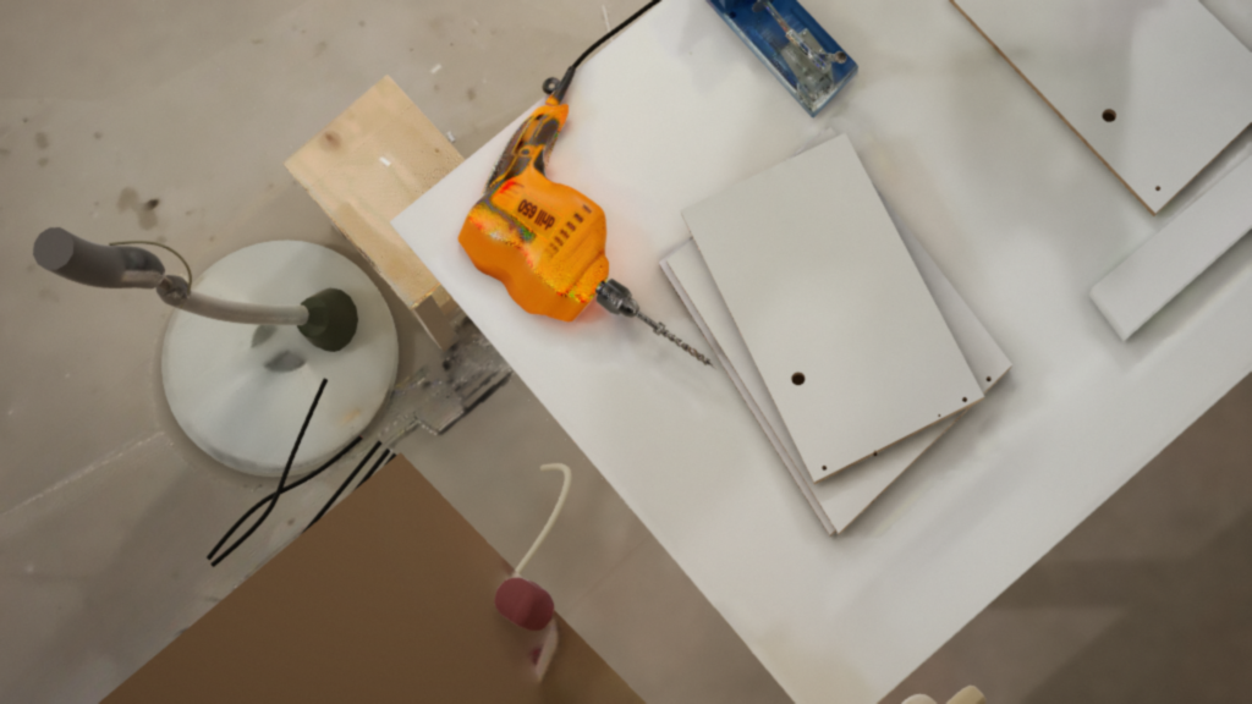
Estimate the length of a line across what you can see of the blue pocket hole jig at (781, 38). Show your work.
Actual span ~ 8.8 cm
Opposite edges: (759, 59), (809, 14)
Apparent span = sqrt((809 - 759)**2 + (59 - 14)**2) = 67 px
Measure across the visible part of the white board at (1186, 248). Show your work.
Actual span ~ 7.2 cm
Opposite edges: (1167, 225), (1205, 269)
Apparent span = sqrt((1205 - 1167)**2 + (269 - 225)**2) = 58 px
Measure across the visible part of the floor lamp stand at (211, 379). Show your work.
Actual span ~ 33.7 cm
Opposite edges: (207, 453), (218, 261)
Apparent span = sqrt((218 - 207)**2 + (453 - 261)**2) = 192 px
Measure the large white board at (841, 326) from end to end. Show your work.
Actual span ~ 38.7 cm
Opposite edges: (764, 171), (899, 441)
Apparent span = sqrt((899 - 764)**2 + (441 - 171)**2) = 302 px
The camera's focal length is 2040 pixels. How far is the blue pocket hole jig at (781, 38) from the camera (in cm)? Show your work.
Depth = focal length * actual span / apparent span = 2040 * 8.8 / 67 = 267.9 cm
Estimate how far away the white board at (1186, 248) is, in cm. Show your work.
Depth = focal length * actual span / apparent span = 2040 * 7.2 / 58 = 253.2 cm
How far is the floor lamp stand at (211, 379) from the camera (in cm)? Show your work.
Depth = focal length * actual span / apparent span = 2040 * 33.7 / 192 = 358.1 cm
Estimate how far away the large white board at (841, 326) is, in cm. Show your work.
Depth = focal length * actual span / apparent span = 2040 * 38.7 / 302 = 261.4 cm
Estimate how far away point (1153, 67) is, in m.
2.613
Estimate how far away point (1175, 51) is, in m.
2.616
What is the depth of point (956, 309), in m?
2.544
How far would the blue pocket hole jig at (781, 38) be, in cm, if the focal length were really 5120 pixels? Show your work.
Depth = focal length * actual span / apparent span = 5120 * 8.8 / 67 = 672.5 cm
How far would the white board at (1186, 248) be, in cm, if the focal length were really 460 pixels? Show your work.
Depth = focal length * actual span / apparent span = 460 * 7.2 / 58 = 57.1 cm
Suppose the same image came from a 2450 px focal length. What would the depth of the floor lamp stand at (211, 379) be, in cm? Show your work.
Depth = focal length * actual span / apparent span = 2450 * 33.7 / 192 = 430.0 cm
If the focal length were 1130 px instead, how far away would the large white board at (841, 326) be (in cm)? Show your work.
Depth = focal length * actual span / apparent span = 1130 * 38.7 / 302 = 144.8 cm
